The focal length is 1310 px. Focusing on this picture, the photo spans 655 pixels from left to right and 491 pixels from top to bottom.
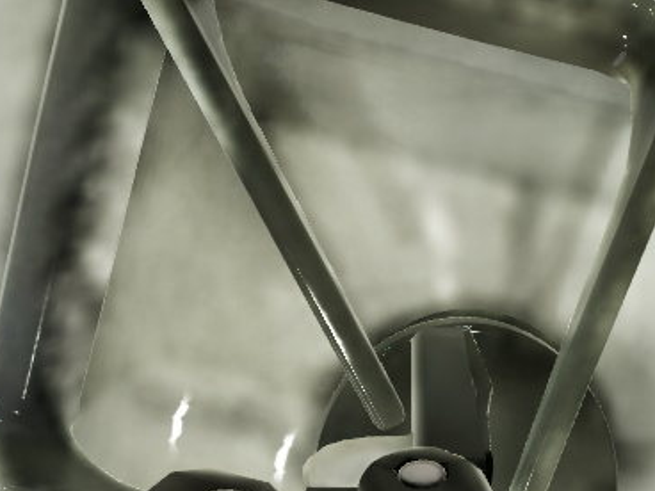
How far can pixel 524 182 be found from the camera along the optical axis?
0.970 feet

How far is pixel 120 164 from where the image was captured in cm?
27.3

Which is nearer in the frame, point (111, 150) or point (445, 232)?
point (111, 150)

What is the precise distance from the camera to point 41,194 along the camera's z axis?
0.270 meters

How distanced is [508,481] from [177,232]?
0.096 m

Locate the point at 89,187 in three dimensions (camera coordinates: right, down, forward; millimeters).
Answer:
(-49, -12, 271)

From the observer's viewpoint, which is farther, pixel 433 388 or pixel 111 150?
pixel 111 150

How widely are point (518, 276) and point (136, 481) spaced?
10.5 centimetres

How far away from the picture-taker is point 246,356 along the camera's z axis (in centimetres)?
30.9

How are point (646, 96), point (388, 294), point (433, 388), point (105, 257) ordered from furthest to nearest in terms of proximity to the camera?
point (388, 294), point (105, 257), point (646, 96), point (433, 388)

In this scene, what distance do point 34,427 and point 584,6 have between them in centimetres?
14.6

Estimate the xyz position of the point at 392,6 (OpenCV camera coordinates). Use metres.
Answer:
(0.013, -0.048, 0.262)

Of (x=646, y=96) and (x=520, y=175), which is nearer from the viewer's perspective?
(x=646, y=96)

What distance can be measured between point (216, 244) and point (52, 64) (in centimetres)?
5.9

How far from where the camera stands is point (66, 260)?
0.276m

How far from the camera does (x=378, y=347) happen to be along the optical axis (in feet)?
0.984

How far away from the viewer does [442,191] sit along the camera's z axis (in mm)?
296

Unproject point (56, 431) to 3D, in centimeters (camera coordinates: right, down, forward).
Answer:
(-6.0, 4.1, 28.9)

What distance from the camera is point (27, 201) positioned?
0.893 ft

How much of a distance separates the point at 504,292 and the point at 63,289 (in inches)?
3.93

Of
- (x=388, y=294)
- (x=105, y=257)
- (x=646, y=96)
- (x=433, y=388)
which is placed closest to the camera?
(x=433, y=388)

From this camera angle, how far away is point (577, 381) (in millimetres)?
262
